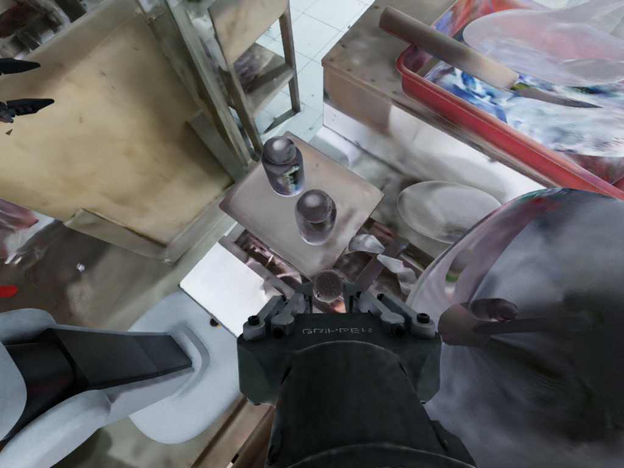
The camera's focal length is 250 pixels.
- How far in front of the end effector tip, along its axis, is the red tray at x=410, y=62?
- about 20.8 cm
- The red tray at x=410, y=62, left of the hand or right of it?
- right
- Depth of the knife at x=459, y=53 from the viewer?
- about 37.3 cm
- Which direction, left or right, aligns the end effector with the knife at x=459, y=53?
- right
- Up or down, in the image from the gripper's camera, to point the fingers at the knife at x=459, y=53?
- up
